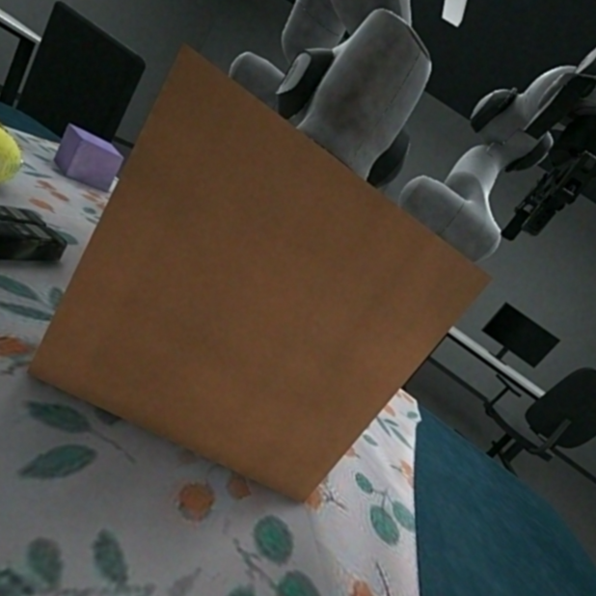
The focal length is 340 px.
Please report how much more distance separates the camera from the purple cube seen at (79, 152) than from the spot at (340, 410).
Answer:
341 mm
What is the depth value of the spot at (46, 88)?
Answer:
1408 mm
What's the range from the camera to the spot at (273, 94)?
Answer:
796 mm
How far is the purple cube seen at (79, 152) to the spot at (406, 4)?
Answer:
535 mm
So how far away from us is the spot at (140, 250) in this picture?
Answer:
208 mm
